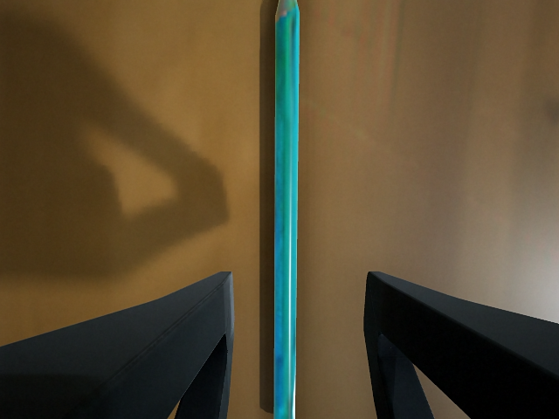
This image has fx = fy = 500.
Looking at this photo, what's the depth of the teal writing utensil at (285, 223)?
It's 14.0 cm away.
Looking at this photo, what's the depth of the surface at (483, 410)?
It's 5.0 cm away.
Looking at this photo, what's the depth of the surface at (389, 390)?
It's 8.8 cm away.
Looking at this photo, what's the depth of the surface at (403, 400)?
It's 8.7 cm away.
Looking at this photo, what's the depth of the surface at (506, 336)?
It's 5.0 cm away.
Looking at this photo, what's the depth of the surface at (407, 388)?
It's 8.8 cm away.
